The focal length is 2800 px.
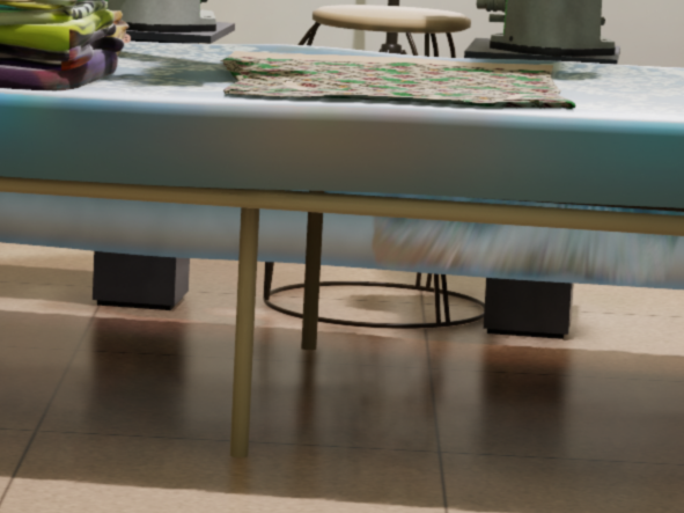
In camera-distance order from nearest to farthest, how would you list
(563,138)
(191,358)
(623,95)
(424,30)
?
(563,138)
(623,95)
(191,358)
(424,30)

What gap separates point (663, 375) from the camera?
4.057 m

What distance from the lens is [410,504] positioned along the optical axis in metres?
3.264

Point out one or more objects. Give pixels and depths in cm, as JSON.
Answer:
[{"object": "lime folded shirt", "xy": [22, 35], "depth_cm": 344.4}, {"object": "stool", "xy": [392, 17], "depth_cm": 428.5}]

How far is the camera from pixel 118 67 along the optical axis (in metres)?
3.784

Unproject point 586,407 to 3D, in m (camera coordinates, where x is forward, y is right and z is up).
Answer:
(3.826, 0.333, -0.205)

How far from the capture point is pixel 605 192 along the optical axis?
329.2cm

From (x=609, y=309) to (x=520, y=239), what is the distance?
0.445m

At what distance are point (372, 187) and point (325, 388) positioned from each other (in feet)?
1.982

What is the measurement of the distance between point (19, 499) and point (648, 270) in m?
1.283

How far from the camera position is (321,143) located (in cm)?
330.2

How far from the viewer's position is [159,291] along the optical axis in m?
4.343

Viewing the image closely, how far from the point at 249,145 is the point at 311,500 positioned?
0.426 metres

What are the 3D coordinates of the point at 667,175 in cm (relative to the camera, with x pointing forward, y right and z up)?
(327.8, 38.0, 9.5)

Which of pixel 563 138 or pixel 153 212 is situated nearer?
pixel 563 138

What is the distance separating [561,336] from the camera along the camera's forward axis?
428.8 cm

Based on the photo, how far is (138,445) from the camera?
3.477 metres

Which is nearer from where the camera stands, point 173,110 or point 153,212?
point 173,110
